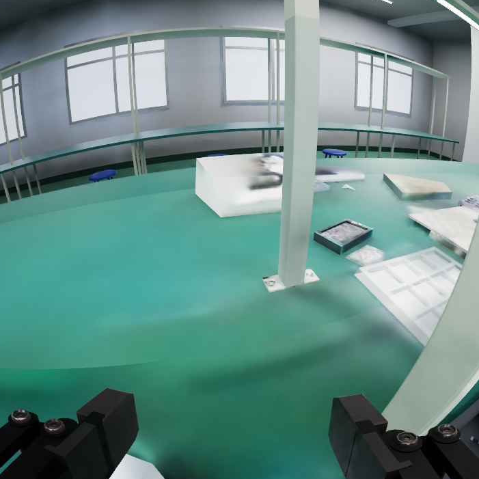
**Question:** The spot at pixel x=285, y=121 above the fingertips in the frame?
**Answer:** yes

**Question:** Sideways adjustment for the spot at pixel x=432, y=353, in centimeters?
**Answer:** right by 11.3

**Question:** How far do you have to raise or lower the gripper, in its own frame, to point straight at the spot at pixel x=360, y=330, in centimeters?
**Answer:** down by 5.2

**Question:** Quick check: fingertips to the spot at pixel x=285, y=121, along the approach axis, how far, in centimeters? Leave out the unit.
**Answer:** 25.0

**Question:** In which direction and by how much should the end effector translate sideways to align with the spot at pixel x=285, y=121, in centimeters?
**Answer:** right by 5.1

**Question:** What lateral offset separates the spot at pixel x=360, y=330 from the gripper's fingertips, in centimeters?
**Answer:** right by 15.9

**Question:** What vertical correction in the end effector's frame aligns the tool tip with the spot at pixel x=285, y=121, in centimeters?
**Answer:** up by 23.4

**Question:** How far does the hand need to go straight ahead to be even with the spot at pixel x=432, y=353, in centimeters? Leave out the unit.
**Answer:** 5.9

